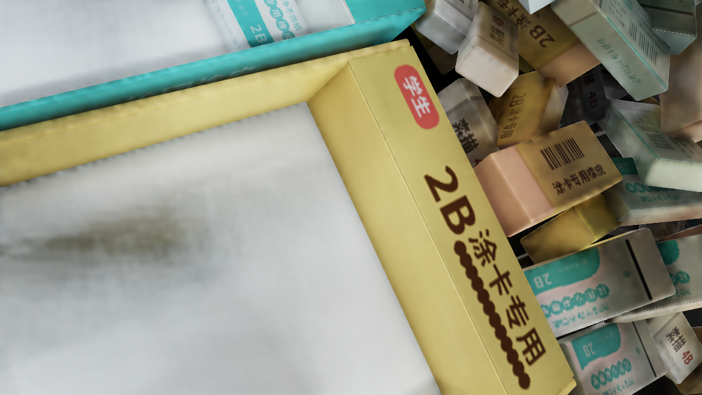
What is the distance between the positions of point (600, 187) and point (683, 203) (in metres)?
0.04

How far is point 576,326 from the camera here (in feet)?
0.64

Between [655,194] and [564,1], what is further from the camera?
[655,194]

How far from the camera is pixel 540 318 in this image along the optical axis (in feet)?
0.60

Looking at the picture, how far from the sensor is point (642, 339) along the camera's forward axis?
21.4 cm

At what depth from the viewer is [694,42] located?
219 mm

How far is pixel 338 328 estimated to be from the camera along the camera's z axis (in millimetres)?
177

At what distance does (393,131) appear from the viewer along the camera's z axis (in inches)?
6.84

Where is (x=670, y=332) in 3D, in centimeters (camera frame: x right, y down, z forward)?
(12.6, 5.3, 22.7)

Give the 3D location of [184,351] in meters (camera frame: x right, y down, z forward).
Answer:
(-0.044, 0.040, 0.150)

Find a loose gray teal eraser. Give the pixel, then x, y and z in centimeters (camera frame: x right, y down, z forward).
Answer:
[614,266], at (9.1, 2.4, 19.8)

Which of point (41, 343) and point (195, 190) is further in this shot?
point (195, 190)

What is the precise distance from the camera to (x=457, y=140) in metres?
0.19

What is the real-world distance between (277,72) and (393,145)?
40 mm

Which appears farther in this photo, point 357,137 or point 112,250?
point 357,137

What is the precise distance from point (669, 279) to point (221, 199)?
153 mm

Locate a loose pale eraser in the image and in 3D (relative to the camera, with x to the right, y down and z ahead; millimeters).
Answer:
(493, 70), at (46, -41, 184)

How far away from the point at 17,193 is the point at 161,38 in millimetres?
62

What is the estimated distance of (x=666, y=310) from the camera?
0.679 feet
